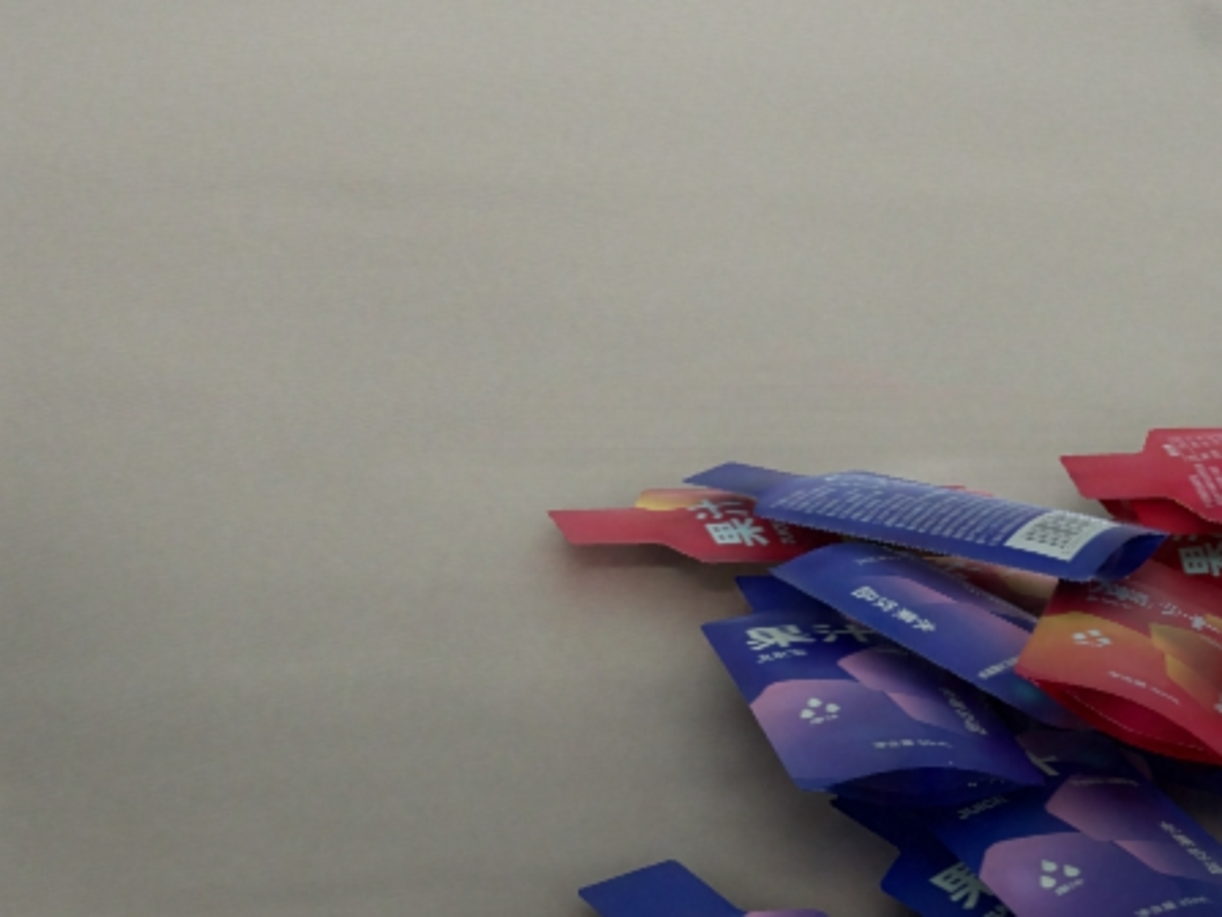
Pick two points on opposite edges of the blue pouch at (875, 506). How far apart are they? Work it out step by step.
Real size ~ 13.5 cm
Edge pixels: (701, 472), (1145, 561)
Size in pixels = sqrt((1145 - 701)**2 + (561 - 472)**2) = 453 px
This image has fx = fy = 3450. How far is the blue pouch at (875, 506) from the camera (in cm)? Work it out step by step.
Depth = focal length * real size / size in pixels = 3450 * 13.5 / 453 = 102.8 cm
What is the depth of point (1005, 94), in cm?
140.8
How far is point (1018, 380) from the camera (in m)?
1.147
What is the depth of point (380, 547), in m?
0.974
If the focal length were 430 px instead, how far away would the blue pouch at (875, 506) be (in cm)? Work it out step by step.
Depth = focal length * real size / size in pixels = 430 * 13.5 / 453 = 12.8 cm
